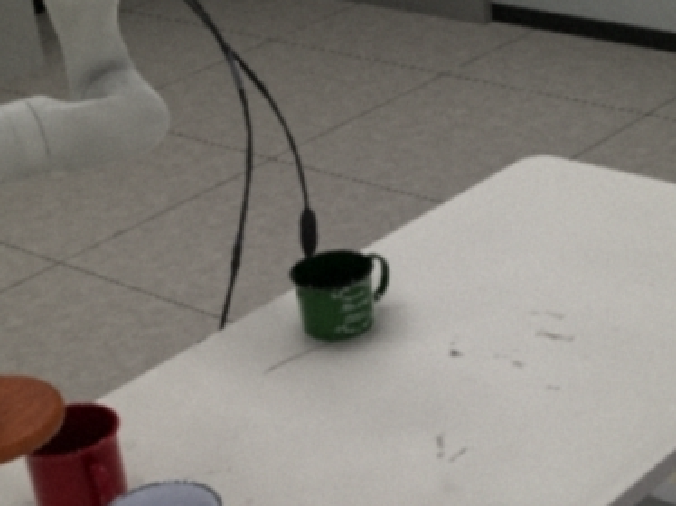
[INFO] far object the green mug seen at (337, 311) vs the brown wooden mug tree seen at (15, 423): The green mug
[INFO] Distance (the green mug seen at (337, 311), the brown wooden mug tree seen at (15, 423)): 48 centimetres
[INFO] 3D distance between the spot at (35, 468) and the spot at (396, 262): 63 centimetres
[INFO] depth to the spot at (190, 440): 183 centimetres
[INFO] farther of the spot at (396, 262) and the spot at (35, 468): The spot at (396, 262)
